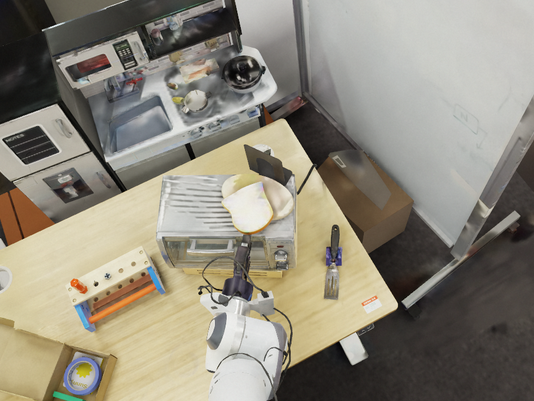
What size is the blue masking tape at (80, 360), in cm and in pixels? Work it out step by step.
Real size ≈ 10.6 cm
Edges: (66, 368), (98, 384)
Size in pixels = sqrt((98 - 66)^2 + (384 - 368)^2) = 36 px
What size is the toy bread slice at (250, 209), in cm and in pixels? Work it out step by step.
Real size ≈ 13.4 cm
Edges: (240, 189), (261, 231)
Size in pixels = sqrt((261 - 240)^2 + (231 - 189)^2) = 47 px
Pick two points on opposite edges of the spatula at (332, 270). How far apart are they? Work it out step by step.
Real size ≈ 22.4 cm
Edges: (331, 299), (335, 224)
Size in pixels = sqrt((335 - 331)^2 + (299 - 224)^2) = 75 px
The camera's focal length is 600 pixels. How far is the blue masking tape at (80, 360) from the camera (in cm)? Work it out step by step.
Distance = focal length * real size / size in pixels = 600 * 10.6 / 36 = 176.7 cm
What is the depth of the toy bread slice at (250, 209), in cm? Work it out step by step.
Distance = focal length * real size / size in pixels = 600 * 13.4 / 47 = 171.1 cm
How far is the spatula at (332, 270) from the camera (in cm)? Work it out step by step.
Distance = focal length * real size / size in pixels = 600 * 22.4 / 75 = 179.2 cm
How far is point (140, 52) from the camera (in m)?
1.895
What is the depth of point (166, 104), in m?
2.152
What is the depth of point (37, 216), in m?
2.748
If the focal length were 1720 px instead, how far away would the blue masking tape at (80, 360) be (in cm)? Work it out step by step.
Distance = focal length * real size / size in pixels = 1720 * 10.6 / 36 = 506.4 cm
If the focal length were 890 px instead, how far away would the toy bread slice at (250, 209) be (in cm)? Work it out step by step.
Distance = focal length * real size / size in pixels = 890 * 13.4 / 47 = 253.7 cm
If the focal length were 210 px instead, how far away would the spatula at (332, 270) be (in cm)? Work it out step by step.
Distance = focal length * real size / size in pixels = 210 * 22.4 / 75 = 62.7 cm
